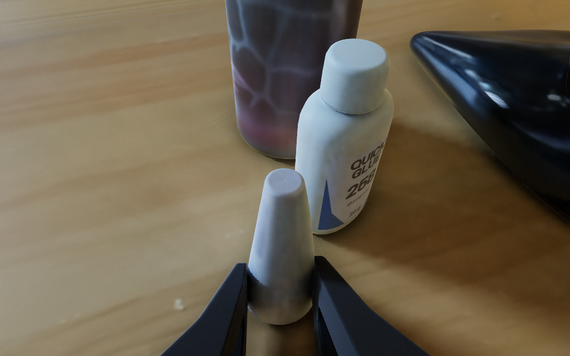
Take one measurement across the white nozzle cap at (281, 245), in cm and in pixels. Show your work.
Physical span ≈ 1.6 cm
Edges: (252, 244), (313, 248)
Apparent span = √((313 − 252)² + (248 − 244)²) = 61 px
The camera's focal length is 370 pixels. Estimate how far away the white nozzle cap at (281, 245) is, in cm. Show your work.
Distance from the camera = focal length × physical span / apparent span = 370 × 1.6 / 61 = 9.7 cm
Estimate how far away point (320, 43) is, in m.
0.124
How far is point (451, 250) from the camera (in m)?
0.138
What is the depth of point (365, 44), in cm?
10.1
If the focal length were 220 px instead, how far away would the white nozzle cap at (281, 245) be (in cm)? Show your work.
Distance from the camera = focal length × physical span / apparent span = 220 × 1.6 / 61 = 5.8 cm
